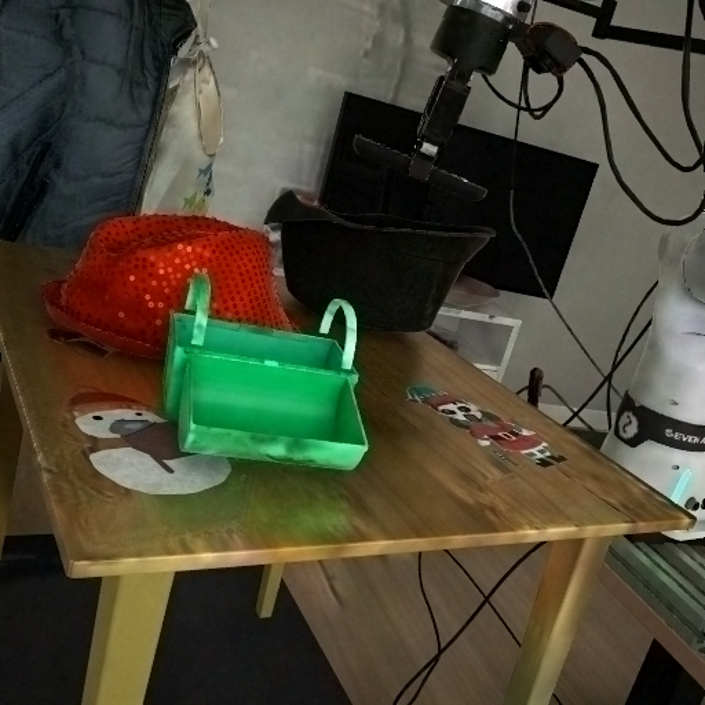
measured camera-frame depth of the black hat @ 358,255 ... 88.8 centimetres
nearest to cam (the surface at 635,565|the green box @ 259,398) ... The green box @ 259,398
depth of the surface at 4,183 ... 100.0 centimetres
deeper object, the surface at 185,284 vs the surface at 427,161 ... The surface at 427,161
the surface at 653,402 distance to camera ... 99.7 centimetres
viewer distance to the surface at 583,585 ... 68.8 centimetres
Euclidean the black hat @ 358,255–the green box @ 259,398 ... 34.5 centimetres
